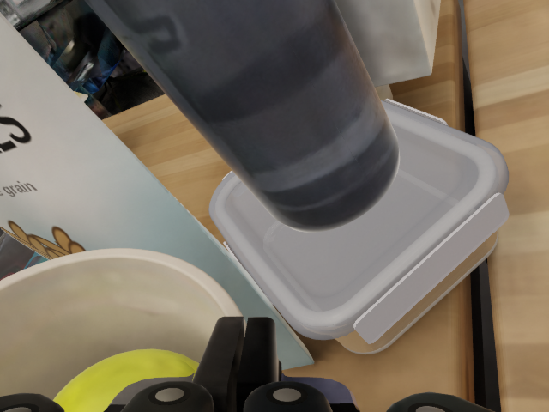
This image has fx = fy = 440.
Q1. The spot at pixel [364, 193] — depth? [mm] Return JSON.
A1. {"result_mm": 230}

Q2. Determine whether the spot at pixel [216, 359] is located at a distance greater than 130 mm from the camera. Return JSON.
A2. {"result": false}

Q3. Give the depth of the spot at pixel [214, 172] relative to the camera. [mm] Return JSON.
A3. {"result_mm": 473}

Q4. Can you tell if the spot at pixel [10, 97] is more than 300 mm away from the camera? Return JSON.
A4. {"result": false}

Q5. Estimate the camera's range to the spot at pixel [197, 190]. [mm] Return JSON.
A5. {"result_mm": 467}

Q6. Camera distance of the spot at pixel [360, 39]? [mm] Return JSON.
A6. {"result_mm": 279}

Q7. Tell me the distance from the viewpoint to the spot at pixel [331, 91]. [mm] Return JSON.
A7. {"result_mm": 194}

